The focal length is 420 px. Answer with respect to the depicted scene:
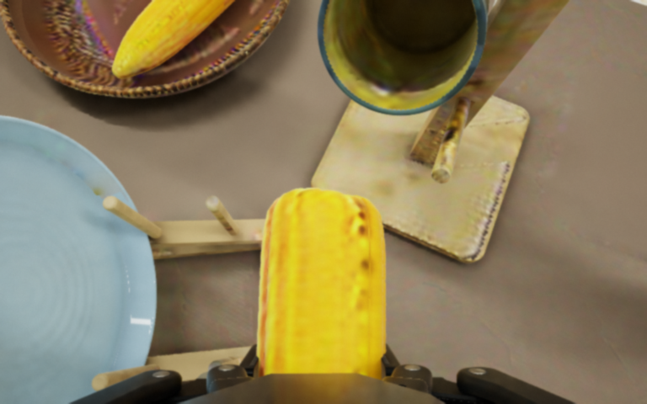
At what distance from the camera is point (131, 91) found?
366mm

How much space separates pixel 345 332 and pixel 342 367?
11mm

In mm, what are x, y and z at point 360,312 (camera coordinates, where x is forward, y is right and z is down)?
(147, 13, 39)

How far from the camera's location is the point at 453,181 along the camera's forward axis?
0.377 m

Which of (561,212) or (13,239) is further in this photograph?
(561,212)

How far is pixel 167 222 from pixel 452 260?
23.9 centimetres

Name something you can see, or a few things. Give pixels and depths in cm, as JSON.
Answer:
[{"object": "corn cob", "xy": [305, 235], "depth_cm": 15.2}, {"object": "wooden plate rack", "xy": [206, 241], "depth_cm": 32.4}]

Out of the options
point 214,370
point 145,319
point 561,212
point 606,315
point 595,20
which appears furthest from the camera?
point 595,20

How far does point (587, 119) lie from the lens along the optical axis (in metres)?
0.414

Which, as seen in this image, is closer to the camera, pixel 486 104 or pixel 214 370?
pixel 214 370

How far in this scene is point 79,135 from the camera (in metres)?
0.398

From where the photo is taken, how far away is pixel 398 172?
379mm

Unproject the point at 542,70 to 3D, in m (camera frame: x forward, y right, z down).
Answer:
(0.430, 0.222, -0.134)

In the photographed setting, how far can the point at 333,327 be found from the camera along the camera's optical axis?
14.2 centimetres

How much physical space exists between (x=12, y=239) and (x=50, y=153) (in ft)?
0.189

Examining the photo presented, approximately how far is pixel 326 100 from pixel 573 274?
0.896 ft

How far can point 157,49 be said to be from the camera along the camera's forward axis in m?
0.380

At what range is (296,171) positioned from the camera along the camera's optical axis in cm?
39.1
